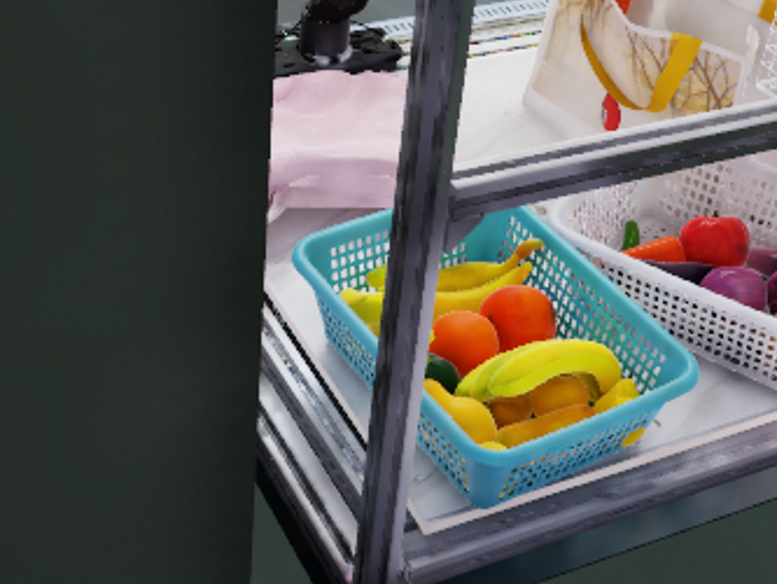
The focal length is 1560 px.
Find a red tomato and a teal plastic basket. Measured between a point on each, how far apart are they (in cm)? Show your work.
Red tomato: at (729, 234), depth ≈ 167.3 cm
Teal plastic basket: at (481, 477), depth ≈ 135.3 cm
Difference in the image plane ≈ 33.7 cm
Depth difference = 167.3 - 135.3 = 32.0 cm
Distance = √(difference in the image plane² + depth difference²) = √(33.7² + 32.0²) = 46.5 cm
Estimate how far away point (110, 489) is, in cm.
109.8
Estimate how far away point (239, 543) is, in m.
1.199
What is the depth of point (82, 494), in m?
1.087
